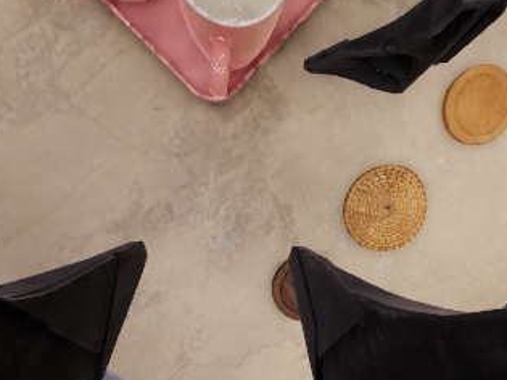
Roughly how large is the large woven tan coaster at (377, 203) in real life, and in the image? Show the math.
Real size ≈ 10.7 cm
Edge pixels: (385, 165), (385, 251)
Apparent size = 251 − 165 = 86 px
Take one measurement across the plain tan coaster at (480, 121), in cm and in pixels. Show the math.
Real size ≈ 9.1 cm
Edge pixels: (478, 64), (478, 144)
Apparent size = 144 − 64 = 80 px
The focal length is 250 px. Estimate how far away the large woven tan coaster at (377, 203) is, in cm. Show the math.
Distance from the camera = focal length × real size ÷ apparent size = 250 × 10.7 ÷ 86 = 31.1 cm
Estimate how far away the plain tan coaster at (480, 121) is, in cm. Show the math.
Distance from the camera = focal length × real size ÷ apparent size = 250 × 9.1 ÷ 80 = 28.4 cm
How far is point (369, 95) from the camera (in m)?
0.29
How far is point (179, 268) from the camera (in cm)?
30.1
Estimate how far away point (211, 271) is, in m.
0.31
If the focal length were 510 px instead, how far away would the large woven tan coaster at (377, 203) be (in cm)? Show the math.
Distance from the camera = focal length × real size ÷ apparent size = 510 × 10.7 ÷ 86 = 63.5 cm
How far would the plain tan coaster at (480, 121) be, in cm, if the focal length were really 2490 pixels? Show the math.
Distance from the camera = focal length × real size ÷ apparent size = 2490 × 9.1 ÷ 80 = 283.2 cm
